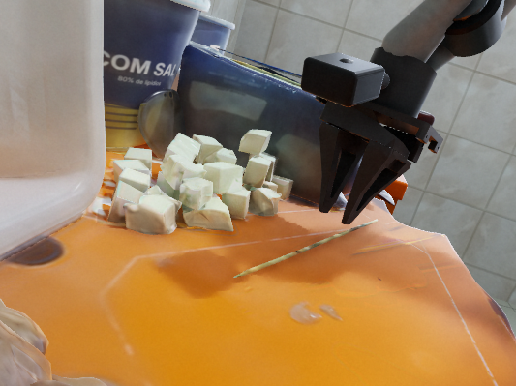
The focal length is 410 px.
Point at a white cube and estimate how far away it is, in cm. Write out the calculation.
Position in the image: (239, 203)
Opposite edges: (233, 214), (236, 191)
Apparent size = √((236 − 233)² + (214 − 191)²) = 23 px
True size ≈ 2.2 cm
Depth = focal length × true size / apparent size = 410 × 2.2 / 23 = 39.2 cm
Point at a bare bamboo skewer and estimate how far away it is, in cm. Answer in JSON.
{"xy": [288, 256], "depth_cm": 33.8}
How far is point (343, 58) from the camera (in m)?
0.275
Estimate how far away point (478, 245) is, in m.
2.109
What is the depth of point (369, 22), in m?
1.870
